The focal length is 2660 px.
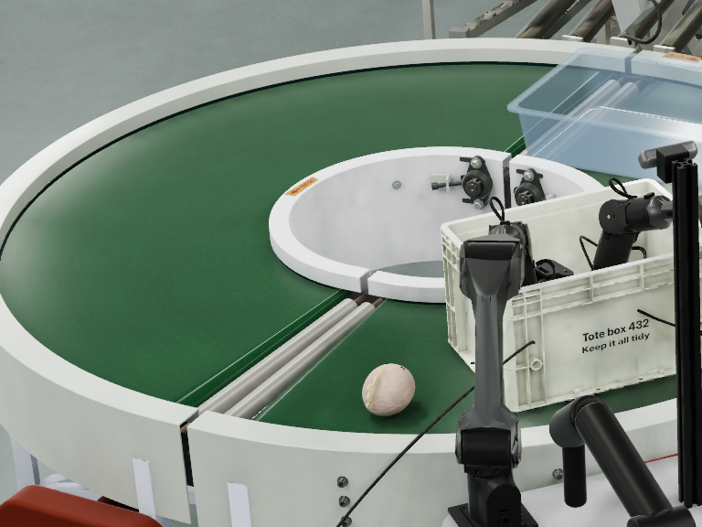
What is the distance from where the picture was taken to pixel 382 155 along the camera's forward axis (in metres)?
5.280

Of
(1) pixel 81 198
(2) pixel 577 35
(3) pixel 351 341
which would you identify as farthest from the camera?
(2) pixel 577 35

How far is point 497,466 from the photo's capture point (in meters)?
4.087

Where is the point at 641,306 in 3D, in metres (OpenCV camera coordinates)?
(0.479, 0.070, 4.389)

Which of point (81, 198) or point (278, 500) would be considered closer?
point (278, 500)

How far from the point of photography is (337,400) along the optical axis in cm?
447.8

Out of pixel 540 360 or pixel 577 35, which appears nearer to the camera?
pixel 540 360

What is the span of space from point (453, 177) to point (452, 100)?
1.195 ft

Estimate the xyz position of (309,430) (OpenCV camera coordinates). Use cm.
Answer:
(-6.8, 27.1, 431.9)

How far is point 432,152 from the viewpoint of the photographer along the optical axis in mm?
5278

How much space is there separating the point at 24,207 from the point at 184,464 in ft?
3.398

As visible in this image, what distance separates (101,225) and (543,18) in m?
1.488

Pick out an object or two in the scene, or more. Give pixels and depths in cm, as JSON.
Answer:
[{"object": "pale pink plush toy", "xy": [385, 389], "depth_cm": 437.3}, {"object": "white round ring", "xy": [360, 213], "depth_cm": 529.1}]

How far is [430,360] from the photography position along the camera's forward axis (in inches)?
180.37

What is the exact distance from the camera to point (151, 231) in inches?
202.04

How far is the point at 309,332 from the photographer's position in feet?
15.451

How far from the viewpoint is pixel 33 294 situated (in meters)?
4.928

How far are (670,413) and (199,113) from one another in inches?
66.56
